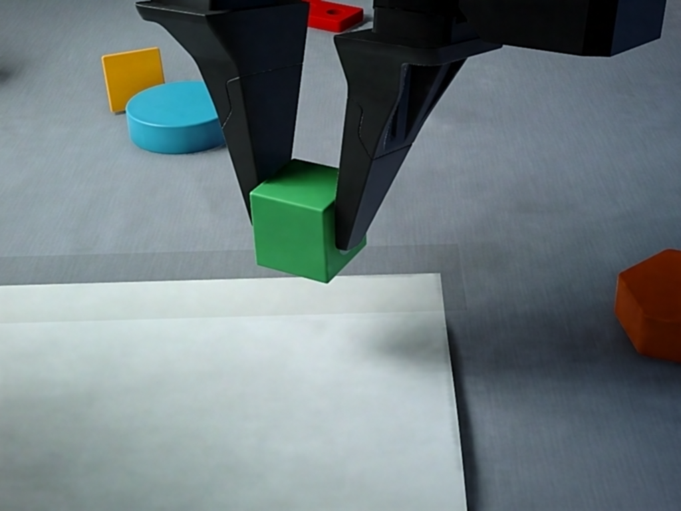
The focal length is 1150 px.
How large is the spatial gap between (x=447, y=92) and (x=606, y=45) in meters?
0.29

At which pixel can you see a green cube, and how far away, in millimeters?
(287, 227), 355 millimeters

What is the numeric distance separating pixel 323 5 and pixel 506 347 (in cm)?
33.4

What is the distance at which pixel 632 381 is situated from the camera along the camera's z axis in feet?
1.19

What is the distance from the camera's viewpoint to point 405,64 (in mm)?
310

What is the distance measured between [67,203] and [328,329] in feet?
0.48

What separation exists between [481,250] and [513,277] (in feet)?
0.07

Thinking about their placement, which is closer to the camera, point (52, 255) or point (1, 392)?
point (1, 392)

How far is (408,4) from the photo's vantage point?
31.9 cm

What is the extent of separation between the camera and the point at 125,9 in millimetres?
687

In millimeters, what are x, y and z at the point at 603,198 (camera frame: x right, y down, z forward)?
(106, -23, 466)

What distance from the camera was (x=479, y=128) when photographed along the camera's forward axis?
528mm

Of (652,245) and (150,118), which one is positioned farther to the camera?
(150,118)

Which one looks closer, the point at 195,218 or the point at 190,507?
the point at 190,507

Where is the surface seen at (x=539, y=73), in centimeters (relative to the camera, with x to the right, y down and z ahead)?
(10.0, -9.2, 58.0)

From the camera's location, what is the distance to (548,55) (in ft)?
1.97

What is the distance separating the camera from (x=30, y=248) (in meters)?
0.45

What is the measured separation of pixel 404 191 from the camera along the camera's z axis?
0.48 metres
